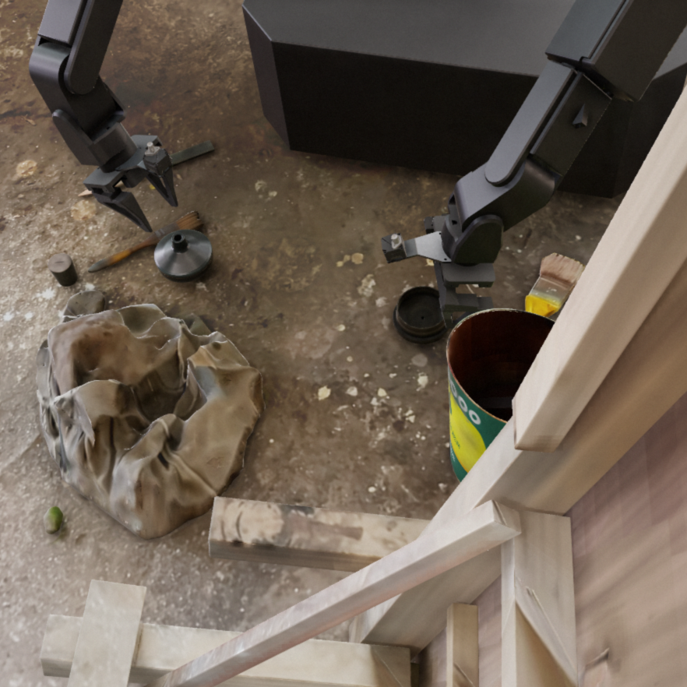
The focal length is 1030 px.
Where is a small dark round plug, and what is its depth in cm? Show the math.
Location: (67, 273)
Opposite edges: (55, 254), (71, 285)
Size in pixels = √((71 - 55)² + (285 - 254)²) = 35 px
True size ≈ 4.9 cm
Distance from the camera = focal length × true size / size in pixels = 1030 × 4.9 / 35 = 144.2 cm
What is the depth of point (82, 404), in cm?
126.8
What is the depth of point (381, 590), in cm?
84.0
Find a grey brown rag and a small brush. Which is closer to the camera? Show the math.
Grey brown rag: pixel (184, 424), depth ≈ 130.7 cm
Small brush: pixel (190, 218), depth ≈ 152.6 cm
Comparison: 130.7 < 152.6
Answer: grey brown rag
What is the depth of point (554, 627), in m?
0.741
